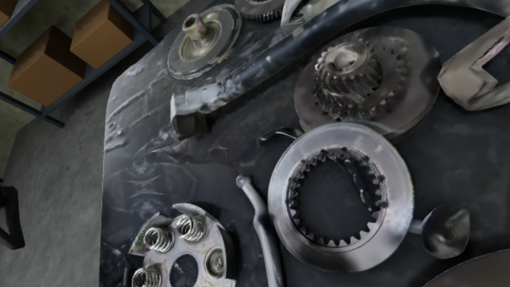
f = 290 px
What width must the gripper clear to close on the silver clutch ring at (390, 221)? Spell it out. -> Ninety-four millimetres
Can you estimate how far the silver clutch ring at (390, 221) is from the dark rounded knob at (436, 232)? Spell it out. -> Twenty-three millimetres
Tell me the distance between the camera and the grey pulley plate at (198, 45). Spell it out. -> Three hundred sixty-five millimetres
